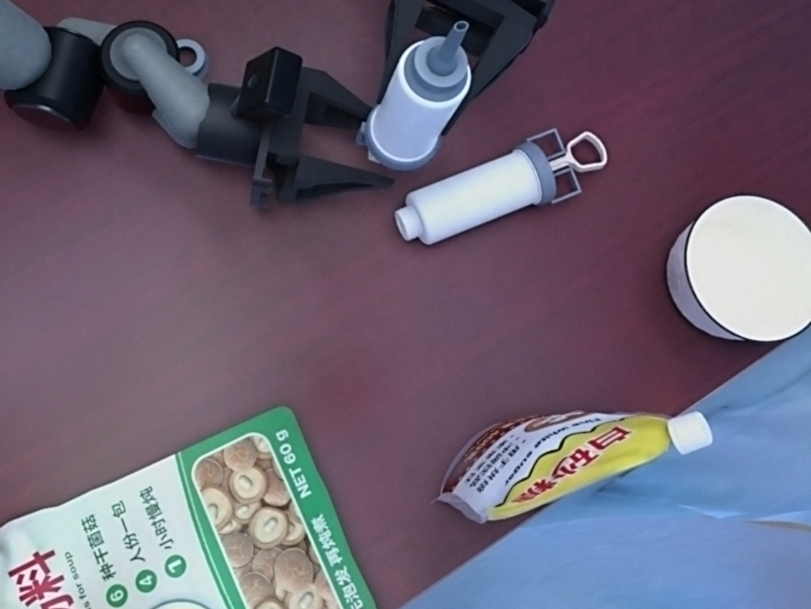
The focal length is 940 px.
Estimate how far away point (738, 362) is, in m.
0.772
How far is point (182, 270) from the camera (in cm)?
73.3
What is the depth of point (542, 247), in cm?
77.7
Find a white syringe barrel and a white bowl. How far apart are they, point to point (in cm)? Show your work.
White syringe barrel: pixel (457, 213), depth ≈ 73.1 cm
White bowl: pixel (734, 246), depth ≈ 79.4 cm
Gap in the image plane ≈ 24.3 cm
Depth gap = 79.4 - 73.1 = 6.3 cm
Distance = √(gap in the image plane² + depth gap²) = √(24.3² + 6.3²) = 25.1 cm
